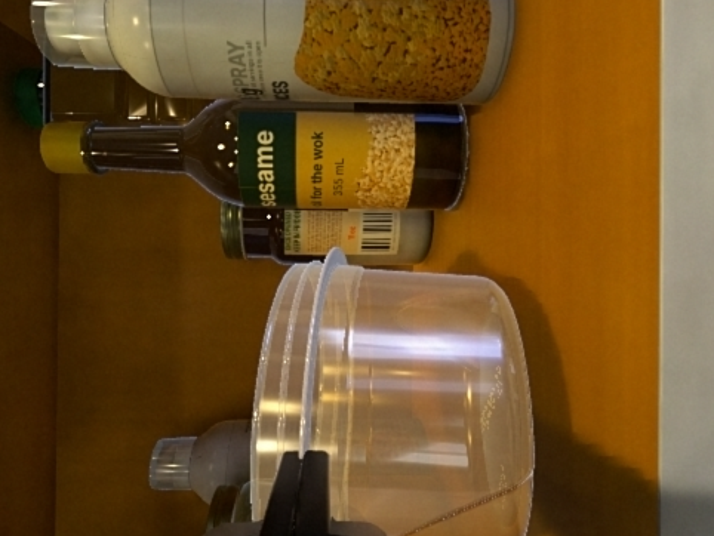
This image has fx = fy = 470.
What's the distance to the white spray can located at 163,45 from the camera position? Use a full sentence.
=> The white spray can located at 163,45 lies at roughly 6.8 inches from the camera.
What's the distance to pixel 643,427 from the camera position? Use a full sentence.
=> Pixel 643,427 lies at roughly 4.6 inches from the camera.
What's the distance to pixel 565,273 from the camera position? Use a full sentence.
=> Pixel 565,273 lies at roughly 5.9 inches from the camera.
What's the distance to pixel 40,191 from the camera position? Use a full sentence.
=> Pixel 40,191 lies at roughly 13.2 inches from the camera.
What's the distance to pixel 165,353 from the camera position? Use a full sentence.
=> Pixel 165,353 lies at roughly 14.9 inches from the camera.
